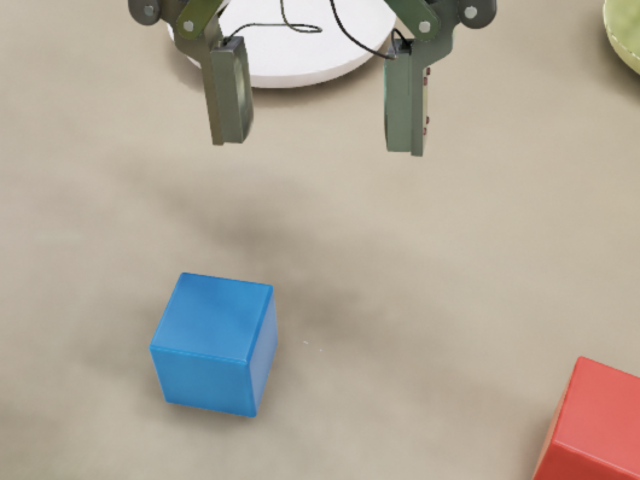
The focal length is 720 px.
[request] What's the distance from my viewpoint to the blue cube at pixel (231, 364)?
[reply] About 32.8 cm
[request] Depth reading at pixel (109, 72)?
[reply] About 57.9 cm
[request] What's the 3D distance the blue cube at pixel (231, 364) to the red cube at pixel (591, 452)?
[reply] About 15.7 cm
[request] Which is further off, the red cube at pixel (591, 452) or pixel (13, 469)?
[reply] Pixel (13, 469)
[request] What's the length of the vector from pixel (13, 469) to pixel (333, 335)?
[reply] About 17.4 cm
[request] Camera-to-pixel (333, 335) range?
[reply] About 39.7 cm
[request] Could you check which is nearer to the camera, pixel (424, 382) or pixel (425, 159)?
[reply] Pixel (424, 382)
